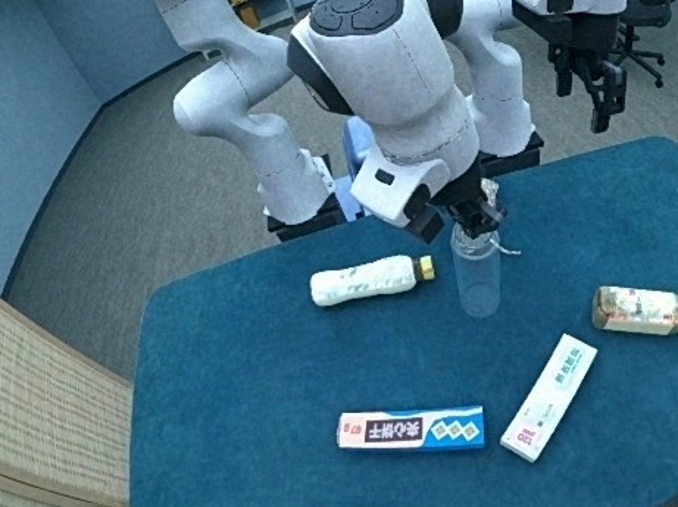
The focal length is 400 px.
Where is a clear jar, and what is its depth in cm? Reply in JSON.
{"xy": [475, 296], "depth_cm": 59.0}
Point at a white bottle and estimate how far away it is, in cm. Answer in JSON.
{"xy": [374, 282], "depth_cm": 67.9}
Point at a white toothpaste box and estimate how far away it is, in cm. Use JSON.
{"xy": [578, 360], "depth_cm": 52.4}
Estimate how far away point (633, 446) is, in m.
0.461
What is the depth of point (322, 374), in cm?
65.5
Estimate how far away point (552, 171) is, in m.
0.802
